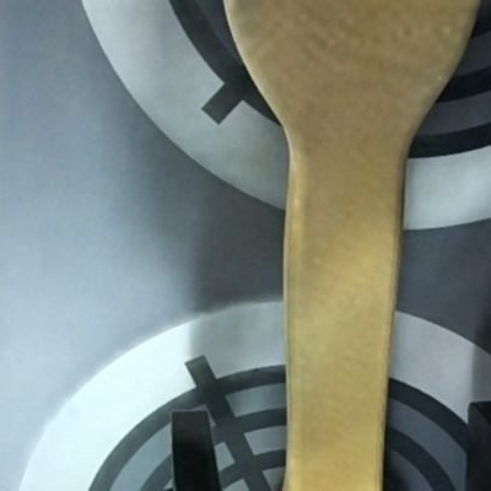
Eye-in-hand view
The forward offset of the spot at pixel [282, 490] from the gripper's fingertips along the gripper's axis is 0.8cm.
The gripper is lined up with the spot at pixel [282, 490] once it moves 0.8cm to the left and 1.2cm down.
